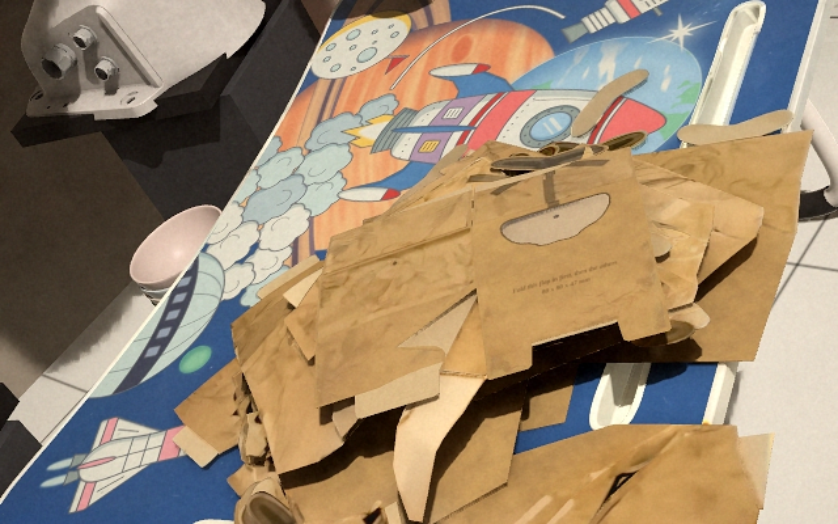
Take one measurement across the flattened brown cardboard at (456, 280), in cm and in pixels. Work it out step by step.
Actual span: about 16.2 cm
Edges: (315, 321), (647, 226)
Span in pixels = sqrt((647 - 315)^2 + (321 - 226)^2) = 345 px
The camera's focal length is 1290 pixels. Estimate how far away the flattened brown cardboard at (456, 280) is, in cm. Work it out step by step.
Depth = focal length * actual span / span in pixels = 1290 * 16.2 / 345 = 60.6 cm
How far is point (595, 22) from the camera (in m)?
0.822
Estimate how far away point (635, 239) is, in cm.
56.8
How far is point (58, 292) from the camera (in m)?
1.317
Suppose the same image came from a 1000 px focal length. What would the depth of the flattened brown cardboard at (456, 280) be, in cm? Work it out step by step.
Depth = focal length * actual span / span in pixels = 1000 * 16.2 / 345 = 47.0 cm
